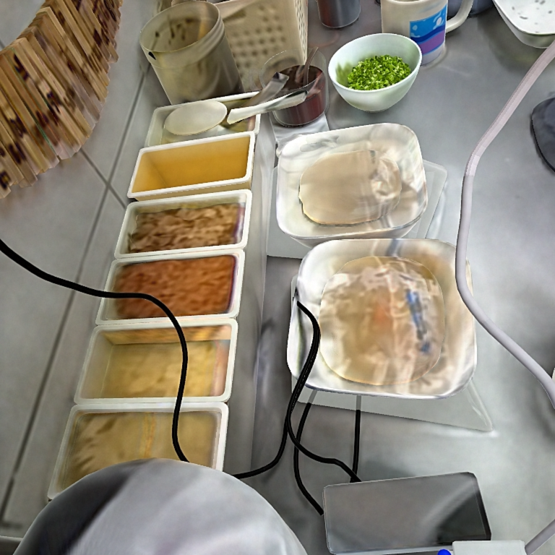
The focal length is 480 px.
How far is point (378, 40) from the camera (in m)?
0.604
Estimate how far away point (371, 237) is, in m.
0.455
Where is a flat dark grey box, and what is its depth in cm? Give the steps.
Pixel: (424, 504)
Edge pixels: (325, 523), (484, 508)
Size in the image = √((484 − 325)² + (523 − 508)²) = 160 px
Physical size ≈ 10.4 cm
Distance = focal length × physical size ÷ size in the image = 480 × 10.4 ÷ 160 = 31.2 cm
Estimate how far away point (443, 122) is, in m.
0.573
